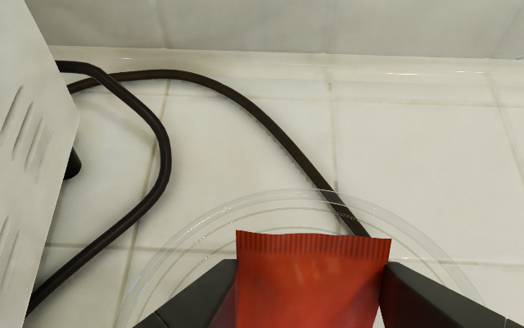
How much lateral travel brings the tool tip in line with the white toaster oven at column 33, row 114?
For the white toaster oven: 11.5 cm to the left.
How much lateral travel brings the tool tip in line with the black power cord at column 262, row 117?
For the black power cord at column 262, row 117: 1.1 cm to the left.
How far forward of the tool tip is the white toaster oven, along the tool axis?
9.5 cm or so.
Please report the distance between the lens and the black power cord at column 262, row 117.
Looks like 27.1 cm.
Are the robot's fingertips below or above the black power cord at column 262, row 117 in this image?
The robot's fingertips appear below the black power cord at column 262, row 117 in the image.
